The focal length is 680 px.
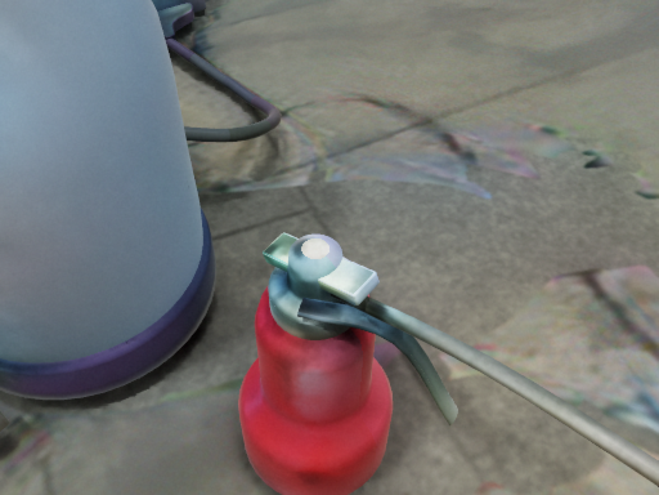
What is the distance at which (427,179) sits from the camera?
48.2 cm

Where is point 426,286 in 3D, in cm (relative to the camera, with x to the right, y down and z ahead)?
(6.0, 2.4, 41.6)

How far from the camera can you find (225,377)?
375 millimetres

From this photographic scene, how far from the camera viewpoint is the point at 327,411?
0.285m

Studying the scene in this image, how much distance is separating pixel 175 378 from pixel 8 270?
0.412ft

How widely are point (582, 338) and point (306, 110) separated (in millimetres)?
274

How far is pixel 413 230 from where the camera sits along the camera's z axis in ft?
1.475

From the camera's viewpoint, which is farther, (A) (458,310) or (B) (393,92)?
(B) (393,92)

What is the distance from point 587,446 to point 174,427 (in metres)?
0.213

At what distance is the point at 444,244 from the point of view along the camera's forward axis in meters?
0.440

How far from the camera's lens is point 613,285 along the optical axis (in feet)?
1.359

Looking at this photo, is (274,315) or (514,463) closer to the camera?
(274,315)

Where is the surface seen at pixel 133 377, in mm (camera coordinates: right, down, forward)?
(-103, 68, 356)

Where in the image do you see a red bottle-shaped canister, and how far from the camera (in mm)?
(331, 431), 297 mm

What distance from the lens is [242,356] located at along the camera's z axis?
1.259 feet

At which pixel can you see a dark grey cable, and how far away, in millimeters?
[215,133], 422 millimeters

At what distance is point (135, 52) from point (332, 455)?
18.8 cm

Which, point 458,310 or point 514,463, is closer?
point 514,463

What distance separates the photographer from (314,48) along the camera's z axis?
1.942 ft
